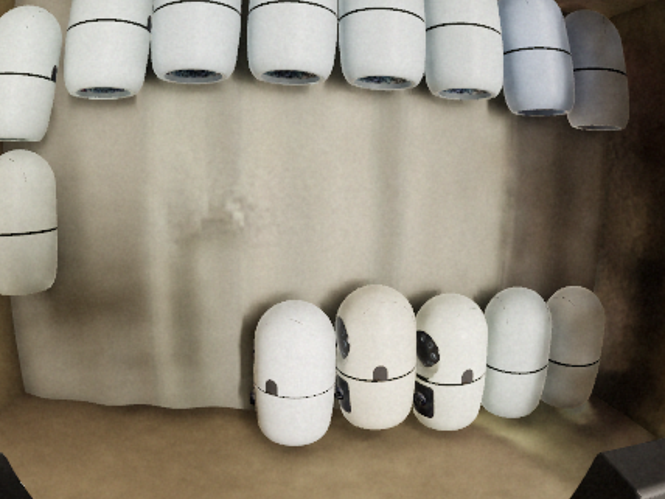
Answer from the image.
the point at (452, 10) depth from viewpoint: 11.8 inches
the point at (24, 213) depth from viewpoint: 10.7 inches
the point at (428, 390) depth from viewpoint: 13.8 inches
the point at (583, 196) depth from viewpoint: 16.2 inches
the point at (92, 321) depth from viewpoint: 13.9 inches
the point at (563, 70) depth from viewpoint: 12.3 inches
